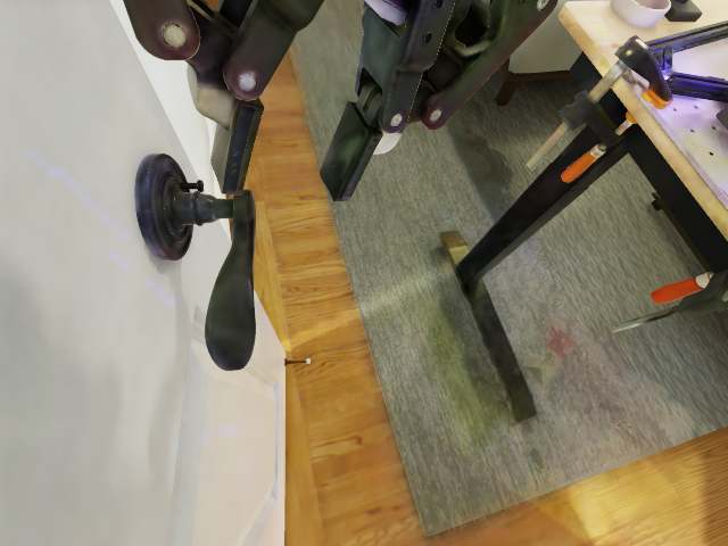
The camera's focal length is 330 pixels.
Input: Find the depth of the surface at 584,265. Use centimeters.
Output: About 133.5cm.
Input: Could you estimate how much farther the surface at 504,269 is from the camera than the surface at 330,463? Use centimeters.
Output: About 32.9cm.
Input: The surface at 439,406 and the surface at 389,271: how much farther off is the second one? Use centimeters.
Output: About 16.6cm.
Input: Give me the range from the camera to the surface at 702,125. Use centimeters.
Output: About 45.1cm.
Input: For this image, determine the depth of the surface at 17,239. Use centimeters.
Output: About 10.3cm.
